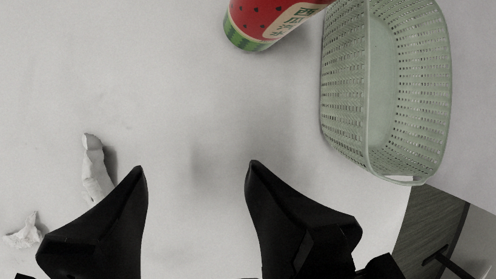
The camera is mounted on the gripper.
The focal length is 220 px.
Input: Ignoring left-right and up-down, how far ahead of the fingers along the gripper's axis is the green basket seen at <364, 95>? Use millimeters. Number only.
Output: 27
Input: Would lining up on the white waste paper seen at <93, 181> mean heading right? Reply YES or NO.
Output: NO.
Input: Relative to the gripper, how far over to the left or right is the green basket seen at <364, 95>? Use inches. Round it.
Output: 5 right
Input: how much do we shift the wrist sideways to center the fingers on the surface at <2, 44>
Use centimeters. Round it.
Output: 26 left
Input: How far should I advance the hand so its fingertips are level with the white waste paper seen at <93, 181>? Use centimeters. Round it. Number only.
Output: 6
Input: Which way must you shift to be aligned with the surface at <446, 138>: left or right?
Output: right
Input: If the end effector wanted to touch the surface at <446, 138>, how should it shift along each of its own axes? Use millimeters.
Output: 270 right, then 12 up, then 14 forward
